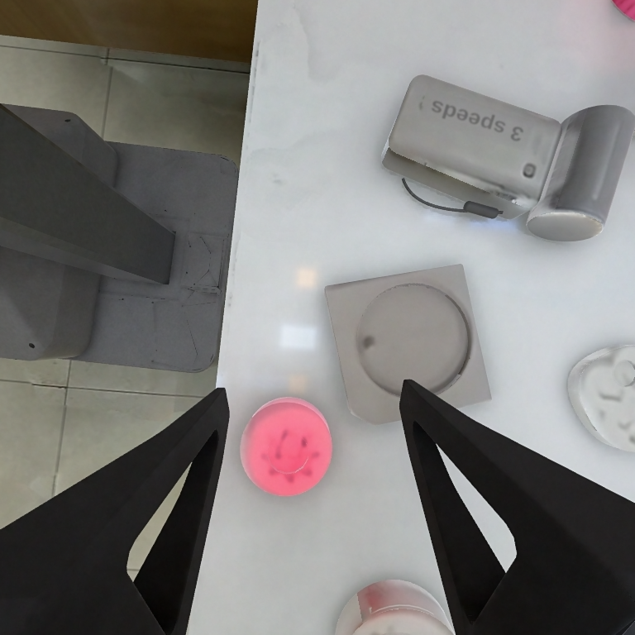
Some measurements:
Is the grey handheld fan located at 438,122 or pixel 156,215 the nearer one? The grey handheld fan located at 438,122
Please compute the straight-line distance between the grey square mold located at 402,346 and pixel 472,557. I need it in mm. 101 millimeters
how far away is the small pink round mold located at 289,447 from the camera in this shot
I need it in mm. 164 millimeters
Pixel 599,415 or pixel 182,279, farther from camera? Pixel 182,279
